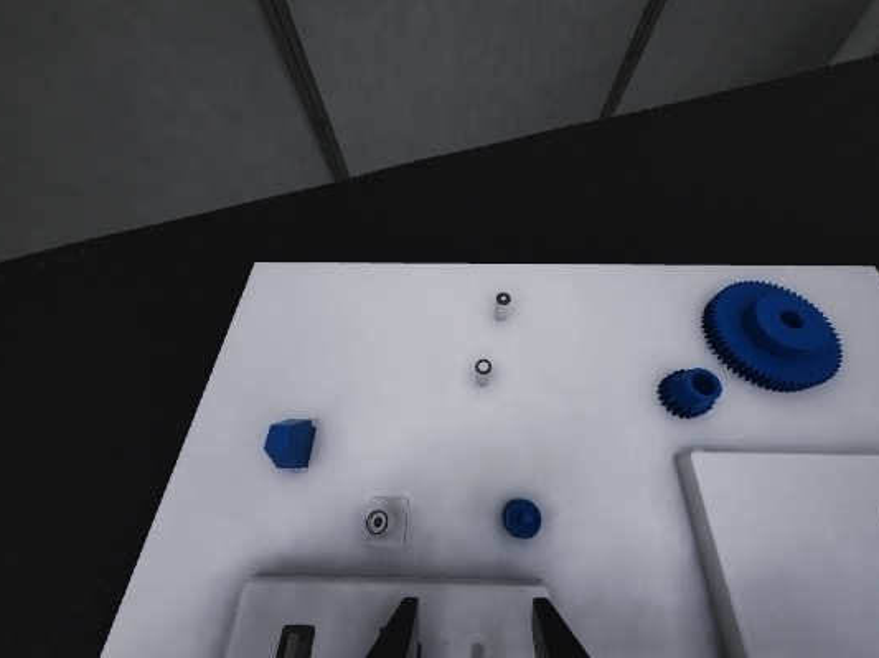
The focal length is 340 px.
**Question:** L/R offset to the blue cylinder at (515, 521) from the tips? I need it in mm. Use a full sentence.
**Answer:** The left/right displacement of the blue cylinder at (515, 521) relative to the tool tip is 17 millimetres right.

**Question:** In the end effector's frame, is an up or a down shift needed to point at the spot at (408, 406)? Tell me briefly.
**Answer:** Move the gripper up.

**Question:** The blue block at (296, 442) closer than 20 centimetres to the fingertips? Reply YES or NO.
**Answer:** YES

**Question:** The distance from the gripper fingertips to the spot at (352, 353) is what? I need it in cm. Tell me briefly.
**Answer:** The spot at (352, 353) lies roughly 13 centimetres from the fingertips.

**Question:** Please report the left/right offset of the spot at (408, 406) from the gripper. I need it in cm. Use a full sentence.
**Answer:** Measured sideways from the fingers, the position of the spot at (408, 406) is 3 centimetres left.

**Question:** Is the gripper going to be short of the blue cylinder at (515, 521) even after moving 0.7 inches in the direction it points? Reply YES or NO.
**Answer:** YES

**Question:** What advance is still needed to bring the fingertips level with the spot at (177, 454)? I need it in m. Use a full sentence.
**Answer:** For the fingertips to be even with the spot at (177, 454), the arm must advance 0.07 metres.

